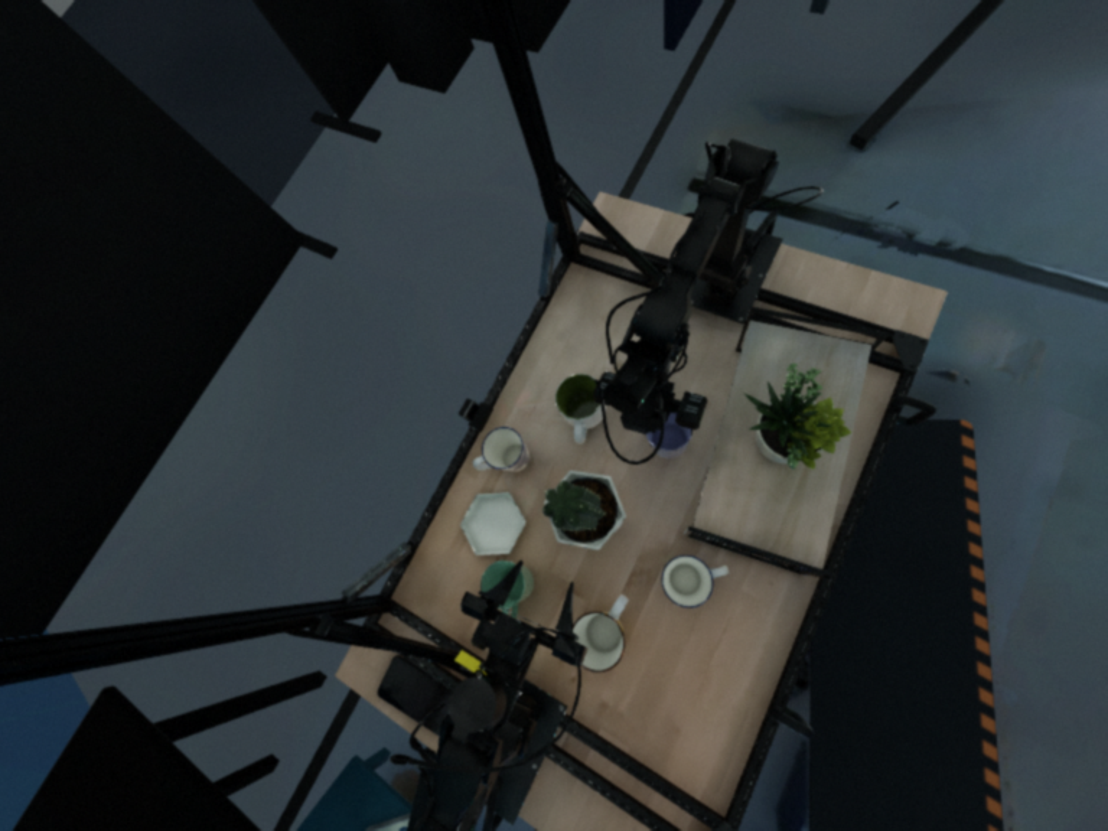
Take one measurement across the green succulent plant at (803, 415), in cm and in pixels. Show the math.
True size ≈ 12.6 cm
Endpoints: (757, 443), (832, 398)
Size in pixels = sqrt((832 - 757)^2 + (443 - 398)^2) = 87 px
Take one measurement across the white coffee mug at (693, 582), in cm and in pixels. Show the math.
True size ≈ 8.6 cm
Endpoints: (662, 573), (712, 588)
Size in pixels = sqrt((712 - 662)^2 + (588 - 573)^2) = 52 px
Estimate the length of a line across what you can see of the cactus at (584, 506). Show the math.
True size ≈ 13.2 cm
Endpoints: (578, 546), (590, 473)
Size in pixels = sqrt((590 - 578)^2 + (546 - 473)^2) = 74 px
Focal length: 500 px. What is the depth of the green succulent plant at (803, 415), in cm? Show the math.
Distance from the camera = focal length * true size / size in pixels = 500 * 12.6 / 87 = 72.4 cm
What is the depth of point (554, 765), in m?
0.902
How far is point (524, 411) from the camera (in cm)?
110.5
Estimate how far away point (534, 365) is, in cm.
113.1
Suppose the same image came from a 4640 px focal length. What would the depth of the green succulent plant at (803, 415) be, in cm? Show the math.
Distance from the camera = focal length * true size / size in pixels = 4640 * 12.6 / 87 = 672.0 cm
